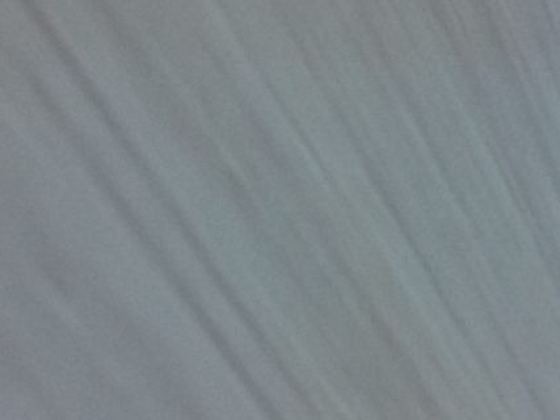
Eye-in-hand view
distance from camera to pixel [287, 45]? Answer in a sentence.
Pixel [287, 45] sits about 27cm away.

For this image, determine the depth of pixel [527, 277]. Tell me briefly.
37cm from the camera.

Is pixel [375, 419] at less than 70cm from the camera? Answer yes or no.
Yes

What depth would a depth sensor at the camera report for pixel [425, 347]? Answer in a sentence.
The depth is 30cm.

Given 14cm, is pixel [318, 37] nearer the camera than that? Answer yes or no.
No

